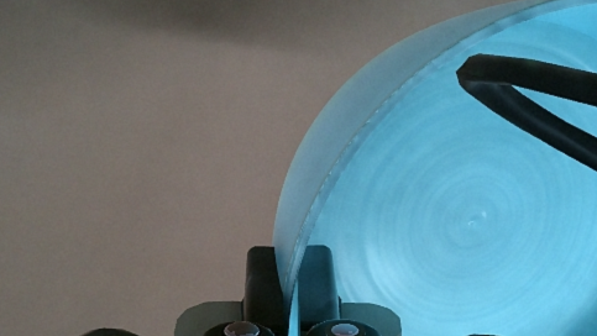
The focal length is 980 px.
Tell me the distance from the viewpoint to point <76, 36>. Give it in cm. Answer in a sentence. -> It's about 31.3 centimeters away.
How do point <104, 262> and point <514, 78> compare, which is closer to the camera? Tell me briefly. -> Going with point <514, 78>.
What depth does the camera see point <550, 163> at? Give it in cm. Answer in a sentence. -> It's 22.9 centimeters away.
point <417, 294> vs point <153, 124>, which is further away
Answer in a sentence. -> Point <153, 124> is deeper.
